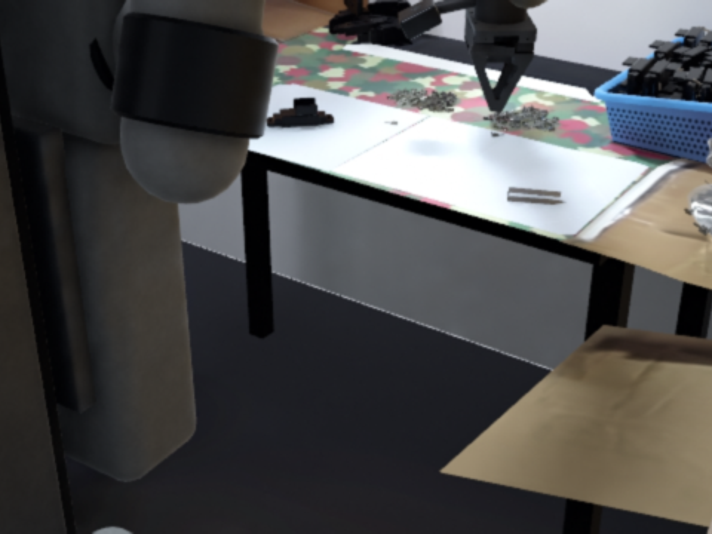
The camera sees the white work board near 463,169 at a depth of 116 centimeters.
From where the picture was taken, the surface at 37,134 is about 70 centimeters away.
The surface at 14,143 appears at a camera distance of 70 centimeters.
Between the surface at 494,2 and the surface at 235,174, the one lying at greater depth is the surface at 494,2.
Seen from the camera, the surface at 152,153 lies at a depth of 64 centimeters.
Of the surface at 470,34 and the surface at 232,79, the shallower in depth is the surface at 232,79.
